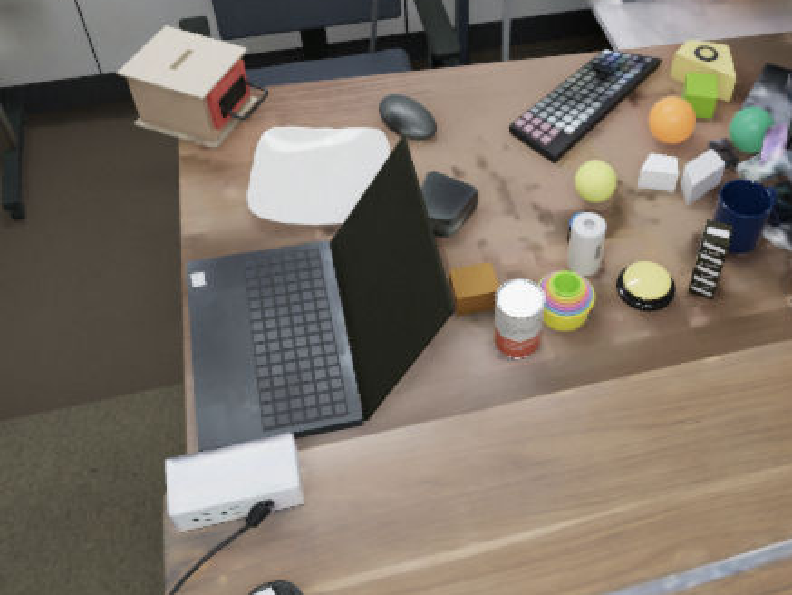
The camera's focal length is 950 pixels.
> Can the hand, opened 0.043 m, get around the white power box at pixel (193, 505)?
Nope.
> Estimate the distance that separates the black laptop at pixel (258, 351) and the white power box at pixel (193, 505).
The direct distance between the black laptop at pixel (258, 351) and the white power box at pixel (193, 505) works out to 0.27 m.
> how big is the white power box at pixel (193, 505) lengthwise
Based on the photo, the length of the white power box at pixel (193, 505) is estimated at 0.14 m.
